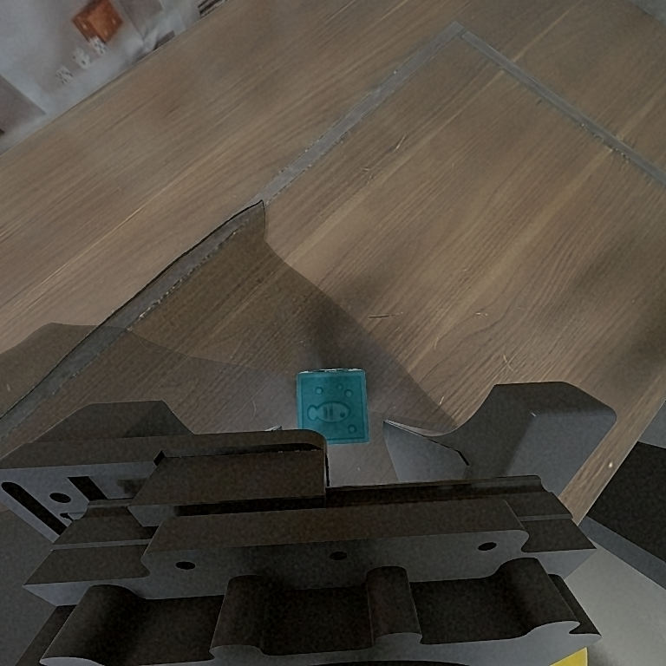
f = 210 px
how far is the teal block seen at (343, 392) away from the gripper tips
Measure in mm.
27
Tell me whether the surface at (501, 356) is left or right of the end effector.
right
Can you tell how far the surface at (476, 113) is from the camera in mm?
272
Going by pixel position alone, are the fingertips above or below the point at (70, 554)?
above
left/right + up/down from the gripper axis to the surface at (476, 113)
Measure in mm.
right: 196 / up: 270
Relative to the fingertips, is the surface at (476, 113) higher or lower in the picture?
higher
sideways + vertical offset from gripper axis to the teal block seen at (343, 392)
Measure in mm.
right: 9 / up: 17
